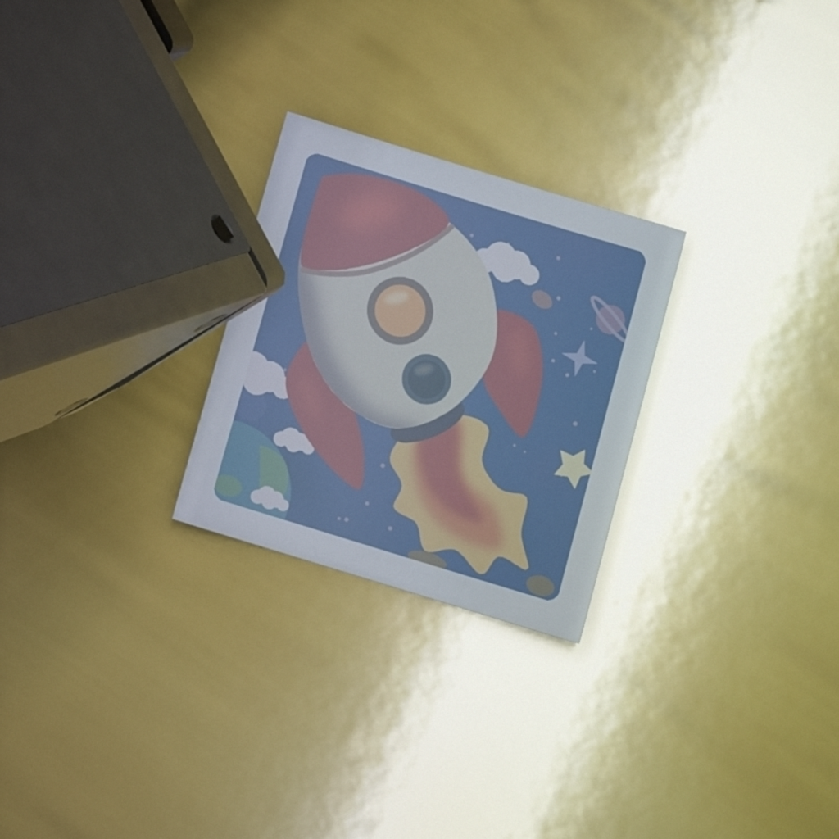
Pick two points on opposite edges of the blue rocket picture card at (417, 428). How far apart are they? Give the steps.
Actual span: about 7.6 cm
Edges: (373, 580), (492, 174)
Apparent span = sqrt((492 - 373)^2 + (580 - 174)^2) = 423 px
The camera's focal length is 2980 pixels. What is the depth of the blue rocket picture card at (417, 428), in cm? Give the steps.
Distance from the camera = focal length * actual span / apparent span = 2980 * 7.6 / 423 = 53.5 cm
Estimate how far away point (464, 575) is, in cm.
52.9
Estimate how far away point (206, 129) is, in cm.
41.2
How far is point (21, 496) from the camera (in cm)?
53.1
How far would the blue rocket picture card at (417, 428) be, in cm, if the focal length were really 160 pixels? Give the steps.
Distance from the camera = focal length * actual span / apparent span = 160 * 7.6 / 423 = 2.9 cm
